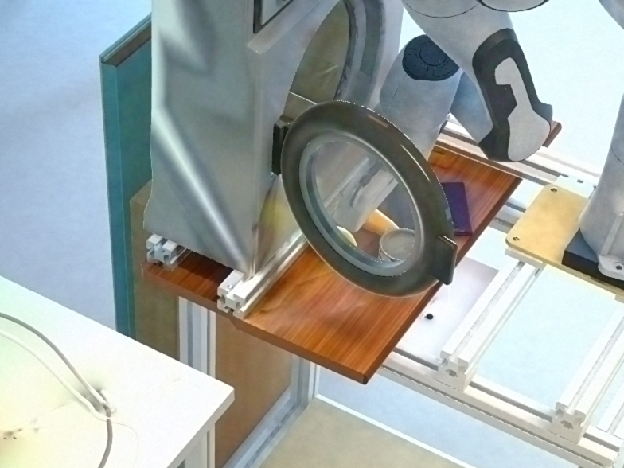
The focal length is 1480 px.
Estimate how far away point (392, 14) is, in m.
1.955
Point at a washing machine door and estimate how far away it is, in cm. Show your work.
Position in the image: (380, 219)
Opposite edges: (318, 103), (414, 295)
Apparent size = sqrt((414 - 318)**2 + (295 - 103)**2) = 215 px
Real size ~ 24.9 cm
Distance from the camera = focal length * real size / apparent size = 1480 * 24.9 / 215 = 171.4 cm
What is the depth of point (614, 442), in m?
1.798
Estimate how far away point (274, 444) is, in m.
2.545
